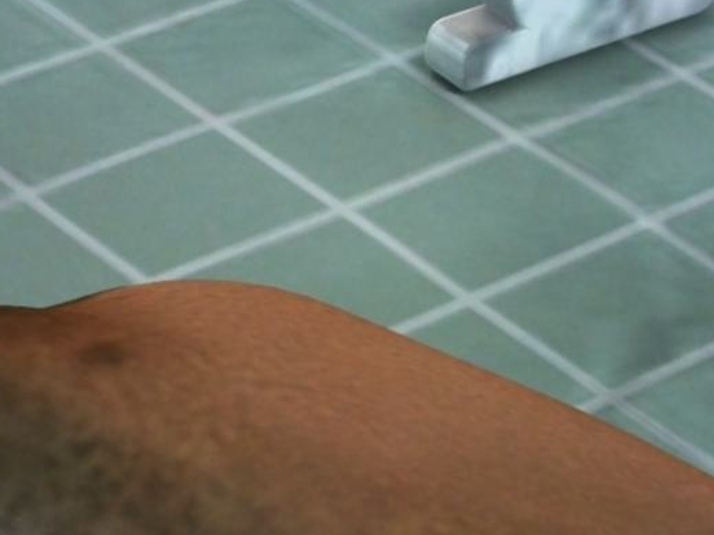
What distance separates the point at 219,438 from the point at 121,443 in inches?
0.55

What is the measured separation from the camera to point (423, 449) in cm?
53.1

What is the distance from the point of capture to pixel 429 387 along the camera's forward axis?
1.791ft

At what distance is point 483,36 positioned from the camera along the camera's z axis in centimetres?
74.6

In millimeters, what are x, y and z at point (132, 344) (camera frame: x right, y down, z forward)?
(-33, 11, 535)

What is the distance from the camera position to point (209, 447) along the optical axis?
0.522 meters

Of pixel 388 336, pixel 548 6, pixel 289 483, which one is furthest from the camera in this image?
pixel 548 6

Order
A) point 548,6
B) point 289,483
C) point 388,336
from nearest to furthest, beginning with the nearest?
1. point 289,483
2. point 388,336
3. point 548,6

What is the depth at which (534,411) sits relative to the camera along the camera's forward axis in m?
0.551

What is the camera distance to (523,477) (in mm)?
532

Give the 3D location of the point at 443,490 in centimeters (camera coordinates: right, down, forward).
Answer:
(1.2, 3.2, 52.4)

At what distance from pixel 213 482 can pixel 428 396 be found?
41 millimetres

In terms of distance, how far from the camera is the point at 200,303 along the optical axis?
21.95 inches

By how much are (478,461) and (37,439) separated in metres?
0.064

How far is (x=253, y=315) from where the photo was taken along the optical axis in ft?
1.819

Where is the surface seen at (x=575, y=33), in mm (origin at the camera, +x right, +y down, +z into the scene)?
(46, -49, 762)

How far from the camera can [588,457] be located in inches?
21.37

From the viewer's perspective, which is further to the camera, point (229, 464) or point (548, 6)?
point (548, 6)

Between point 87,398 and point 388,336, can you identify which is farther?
point 388,336

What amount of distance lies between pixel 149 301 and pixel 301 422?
0.138 feet

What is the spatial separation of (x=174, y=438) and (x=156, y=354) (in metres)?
0.016

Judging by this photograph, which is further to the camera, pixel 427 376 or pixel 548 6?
pixel 548 6
